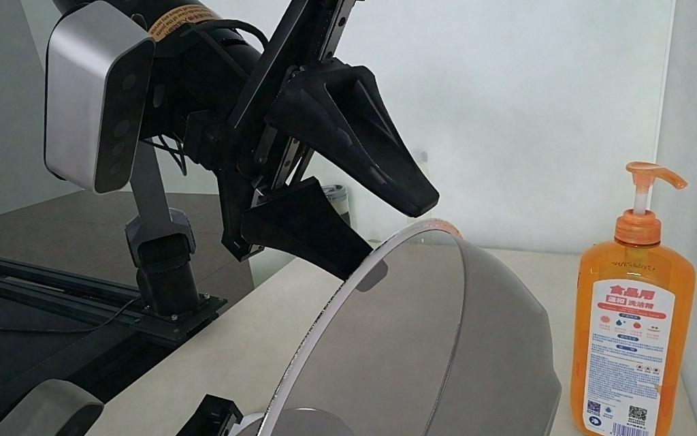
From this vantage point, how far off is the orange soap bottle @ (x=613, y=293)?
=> 390 millimeters
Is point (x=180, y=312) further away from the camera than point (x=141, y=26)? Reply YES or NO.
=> YES
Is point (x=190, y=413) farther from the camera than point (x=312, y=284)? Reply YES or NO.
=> NO
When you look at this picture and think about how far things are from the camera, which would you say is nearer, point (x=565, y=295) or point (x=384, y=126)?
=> point (x=384, y=126)
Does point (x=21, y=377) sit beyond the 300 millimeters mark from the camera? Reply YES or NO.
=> YES
